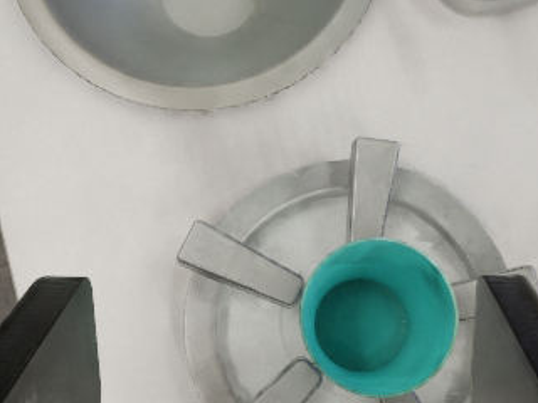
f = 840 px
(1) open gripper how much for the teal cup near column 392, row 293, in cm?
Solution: About 5.0 centimeters.
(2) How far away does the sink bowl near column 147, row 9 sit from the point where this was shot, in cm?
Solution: I'd estimate 42.4 centimeters.
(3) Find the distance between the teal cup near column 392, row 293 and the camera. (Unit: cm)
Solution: Around 32.6 centimeters.
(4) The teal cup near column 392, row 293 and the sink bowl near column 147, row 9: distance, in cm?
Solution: The distance is about 19.9 centimeters.
